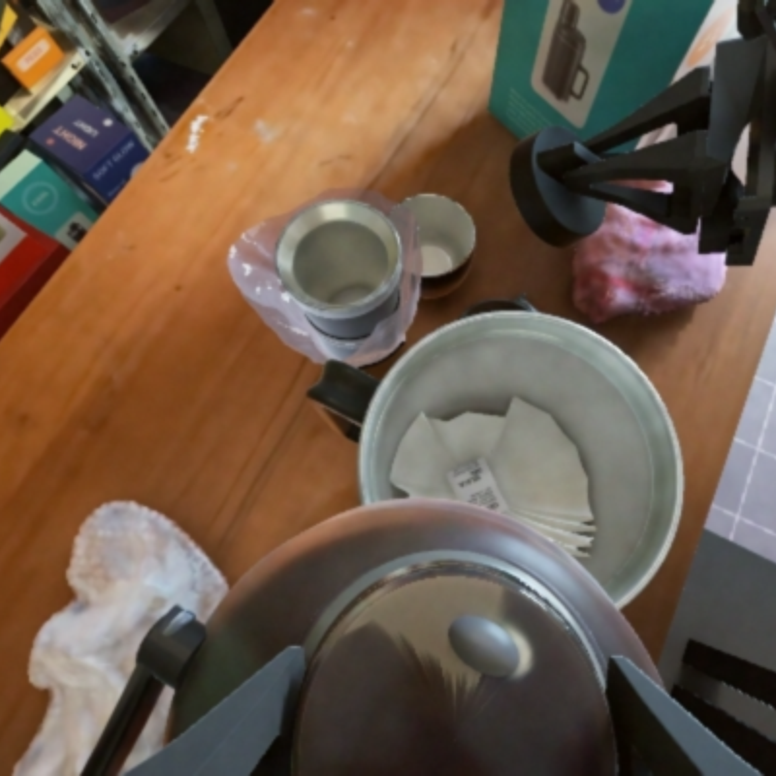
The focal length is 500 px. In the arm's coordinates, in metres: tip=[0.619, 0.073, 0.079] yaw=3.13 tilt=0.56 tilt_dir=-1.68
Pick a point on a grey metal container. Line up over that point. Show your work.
Grey metal container: at (441, 387)
Where the gripper would land: (451, 667)
Gap right in the picture ≈ 0.002 m
Gap up in the picture ≈ 0.110 m
Picture right, in the arm's axes = (cos(yaw), sin(yaw)) = (cos(3.13), sin(3.13)) = (-1.000, 0.012)
Picture up, in the arm's axes = (-sin(yaw), cos(yaw)) = (-0.012, -1.000)
Move = gap right * picture right + gap up * picture up = 0.002 * (-1.000, 0.012) + 0.110 * (-0.012, -1.000) = (-0.003, -0.110) m
New position = tip + move = (0.619, 0.073) + (-0.003, -0.110) = (0.616, -0.037) m
Distance to move = sqrt((-0.003)^2 + (-0.110)^2) = 0.110 m
Lined up already (within 0.02 m)? 0.110 >= 0.02, so no
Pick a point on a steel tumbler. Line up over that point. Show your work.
Steel tumbler: at (317, 280)
Where the gripper would land: (451, 667)
Gap right in the picture ≈ -0.080 m
Gap up in the picture ≈ 0.186 m
Picture right, in the arm's axes = (cos(yaw), sin(yaw)) = (cos(3.13), sin(3.13)) = (-1.000, 0.012)
Picture up, in the arm's axes = (-sin(yaw), cos(yaw)) = (-0.012, -1.000)
Move = gap right * picture right + gap up * picture up = -0.080 * (-1.000, 0.012) + 0.186 * (-0.012, -1.000) = (0.078, -0.187) m
New position = tip + move = (0.619, 0.073) + (0.078, -0.187) = (0.697, -0.114) m
Distance to move = sqrt(0.078^2 + (-0.187)^2) = 0.203 m
Lined up already (within 0.02 m)? 0.203 >= 0.02, so no
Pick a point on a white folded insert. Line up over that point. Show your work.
White folded insert: at (517, 443)
Where the gripper would land: (451, 667)
Gap right in the picture ≈ 0.057 m
Gap up in the picture ≈ 0.091 m
Picture right, in the arm's axes = (cos(yaw), sin(yaw)) = (cos(3.13), sin(3.13)) = (-1.000, 0.012)
Picture up, in the arm's axes = (-sin(yaw), cos(yaw)) = (-0.012, -1.000)
Move = gap right * picture right + gap up * picture up = 0.057 * (-1.000, 0.012) + 0.091 * (-0.012, -1.000) = (-0.058, -0.090) m
New position = tip + move = (0.619, 0.073) + (-0.058, -0.090) = (0.561, -0.017) m
Distance to move = sqrt((-0.058)^2 + (-0.090)^2) = 0.107 m
Lined up already (within 0.02 m)? 0.107 >= 0.02, so no
